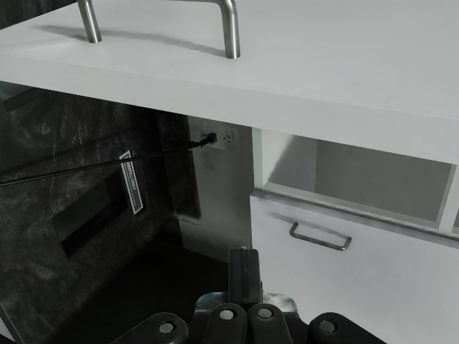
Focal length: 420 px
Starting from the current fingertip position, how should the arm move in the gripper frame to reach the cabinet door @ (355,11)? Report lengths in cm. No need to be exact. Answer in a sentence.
Shift 7 centimeters to the right, 10 centimeters up and 14 centimeters forward.

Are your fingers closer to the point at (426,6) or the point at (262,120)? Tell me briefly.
Closer one's the point at (262,120).

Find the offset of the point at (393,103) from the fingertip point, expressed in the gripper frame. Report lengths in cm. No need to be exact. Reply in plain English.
6 centimeters to the right, 7 centimeters up and 2 centimeters forward to reach the point at (393,103).

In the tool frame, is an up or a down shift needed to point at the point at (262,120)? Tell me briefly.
It's up in the gripper's frame.

